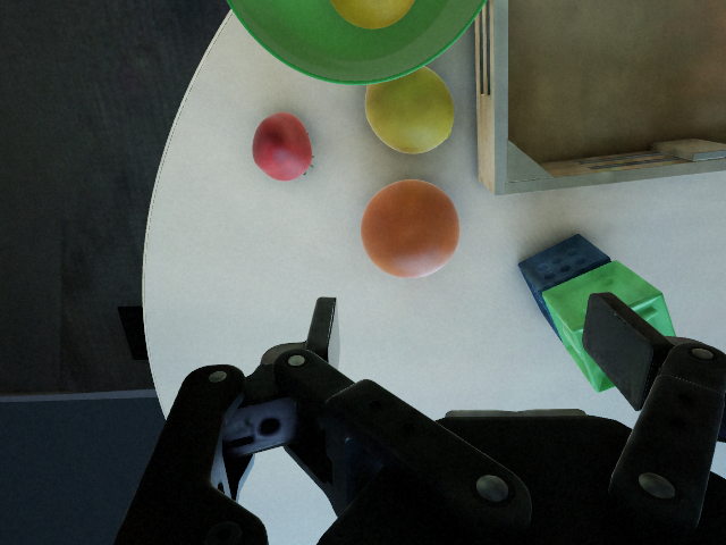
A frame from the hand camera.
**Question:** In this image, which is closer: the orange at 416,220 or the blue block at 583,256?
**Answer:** the orange

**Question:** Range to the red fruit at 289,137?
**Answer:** 0.292 m

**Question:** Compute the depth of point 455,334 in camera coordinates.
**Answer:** 0.402 m

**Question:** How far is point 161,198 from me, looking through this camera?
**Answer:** 0.361 m

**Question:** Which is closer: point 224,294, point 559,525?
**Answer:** point 559,525

